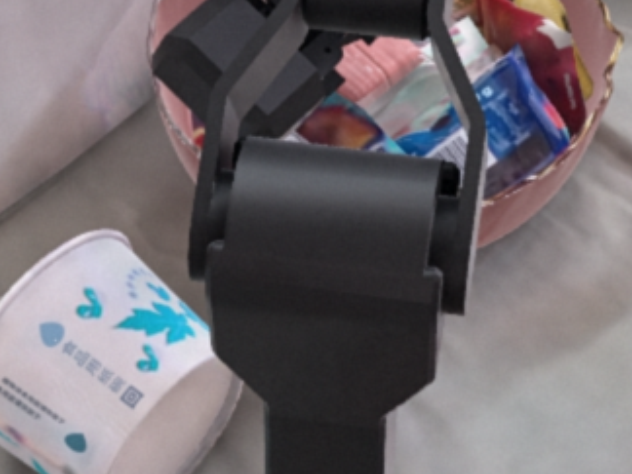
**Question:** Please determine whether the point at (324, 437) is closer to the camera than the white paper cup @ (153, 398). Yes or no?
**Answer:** yes

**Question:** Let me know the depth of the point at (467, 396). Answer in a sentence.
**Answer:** The point at (467, 396) has a depth from the camera of 1202 mm.

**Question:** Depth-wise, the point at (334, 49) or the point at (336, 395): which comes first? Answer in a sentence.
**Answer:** The nearer to the camera, of the point at (334, 49) and the point at (336, 395), is the point at (336, 395).

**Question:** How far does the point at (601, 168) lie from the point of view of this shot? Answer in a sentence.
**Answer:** The z-distance from the camera to the point at (601, 168) is 1282 mm.

